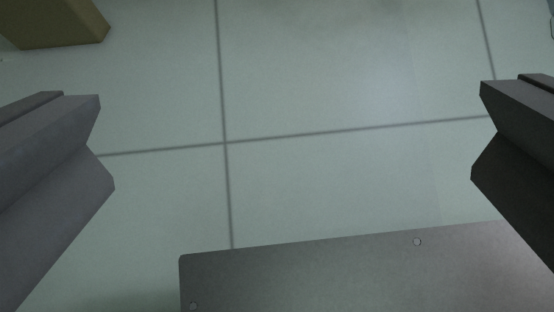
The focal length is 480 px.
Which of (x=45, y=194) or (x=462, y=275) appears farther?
(x=462, y=275)

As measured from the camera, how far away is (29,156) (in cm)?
7.1

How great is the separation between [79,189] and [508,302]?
564mm

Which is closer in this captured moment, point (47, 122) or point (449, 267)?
point (47, 122)

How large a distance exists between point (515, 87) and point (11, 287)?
8.8cm

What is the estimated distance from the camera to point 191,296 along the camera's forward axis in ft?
1.838

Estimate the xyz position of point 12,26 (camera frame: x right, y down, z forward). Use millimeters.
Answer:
(-560, -273, 1017)

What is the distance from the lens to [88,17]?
103.1 cm

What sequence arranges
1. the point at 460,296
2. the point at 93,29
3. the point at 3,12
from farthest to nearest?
the point at 93,29 > the point at 3,12 > the point at 460,296

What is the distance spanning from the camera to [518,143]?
87mm

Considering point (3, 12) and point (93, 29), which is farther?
point (93, 29)

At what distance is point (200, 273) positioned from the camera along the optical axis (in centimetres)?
56.6

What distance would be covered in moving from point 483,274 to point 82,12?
2.957ft

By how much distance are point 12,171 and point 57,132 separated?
0.014m

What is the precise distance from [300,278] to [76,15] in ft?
2.490

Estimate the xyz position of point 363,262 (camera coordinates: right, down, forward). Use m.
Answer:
(0.101, 0.124, 0.560)

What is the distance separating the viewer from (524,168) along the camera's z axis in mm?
84

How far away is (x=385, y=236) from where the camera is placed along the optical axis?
566 mm

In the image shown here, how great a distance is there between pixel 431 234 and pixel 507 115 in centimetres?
51.1

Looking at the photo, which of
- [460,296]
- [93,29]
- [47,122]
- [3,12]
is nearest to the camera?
[47,122]

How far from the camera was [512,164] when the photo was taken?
0.088m

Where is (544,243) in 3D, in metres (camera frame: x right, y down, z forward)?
(0.040, 0.013, 0.071)

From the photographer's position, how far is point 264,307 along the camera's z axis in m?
0.553
